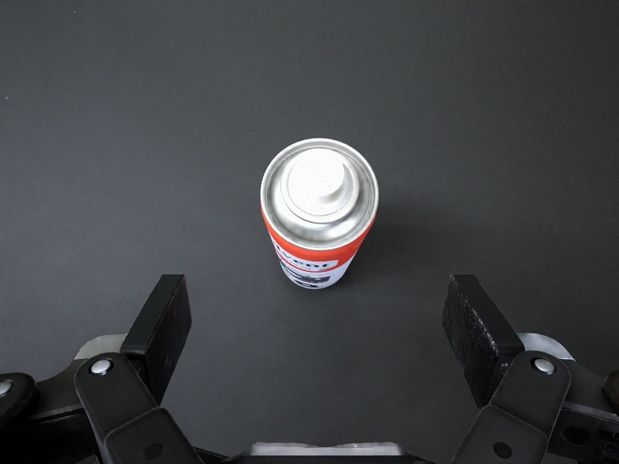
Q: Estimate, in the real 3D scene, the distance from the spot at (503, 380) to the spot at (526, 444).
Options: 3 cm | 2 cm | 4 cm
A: 2 cm
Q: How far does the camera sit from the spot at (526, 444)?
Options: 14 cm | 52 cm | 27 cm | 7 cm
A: 7 cm
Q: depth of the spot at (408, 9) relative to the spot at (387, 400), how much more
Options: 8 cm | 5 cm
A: 8 cm
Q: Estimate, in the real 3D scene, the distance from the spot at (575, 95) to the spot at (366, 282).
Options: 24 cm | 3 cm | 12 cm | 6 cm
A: 24 cm
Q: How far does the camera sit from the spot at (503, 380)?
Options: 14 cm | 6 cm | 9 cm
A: 9 cm
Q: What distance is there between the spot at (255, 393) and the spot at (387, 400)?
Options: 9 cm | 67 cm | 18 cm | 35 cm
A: 9 cm
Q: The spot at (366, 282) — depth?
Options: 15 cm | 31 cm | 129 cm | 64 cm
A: 31 cm
